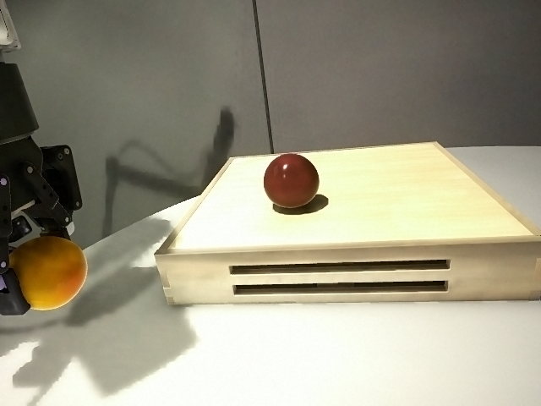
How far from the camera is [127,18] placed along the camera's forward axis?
1184mm

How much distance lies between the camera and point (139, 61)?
4.052ft

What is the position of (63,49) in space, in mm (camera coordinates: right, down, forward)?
(-747, -555, 1303)

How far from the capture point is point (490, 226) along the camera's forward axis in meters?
0.280

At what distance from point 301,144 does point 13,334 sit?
983 mm

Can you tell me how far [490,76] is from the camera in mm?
954

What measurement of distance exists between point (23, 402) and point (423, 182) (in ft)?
1.265

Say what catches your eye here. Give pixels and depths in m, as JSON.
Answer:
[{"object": "round yellow fruit", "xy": [34, 260], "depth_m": 0.268}, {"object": "dark red plum", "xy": [280, 181], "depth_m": 0.330}, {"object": "wooden tray", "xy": [374, 199], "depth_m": 0.351}]

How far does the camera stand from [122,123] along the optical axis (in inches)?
53.55

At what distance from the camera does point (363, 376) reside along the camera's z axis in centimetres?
23.0

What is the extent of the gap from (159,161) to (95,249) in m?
0.989

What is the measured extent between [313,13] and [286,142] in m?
0.386

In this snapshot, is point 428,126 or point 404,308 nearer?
point 404,308

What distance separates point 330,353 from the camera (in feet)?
0.820

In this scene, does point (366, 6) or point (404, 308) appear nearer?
point (404, 308)

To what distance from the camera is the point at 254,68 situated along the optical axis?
1.129m

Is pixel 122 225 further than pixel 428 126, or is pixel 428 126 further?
pixel 122 225

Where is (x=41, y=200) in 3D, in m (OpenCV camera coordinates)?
(-0.181, -0.002, 0.285)
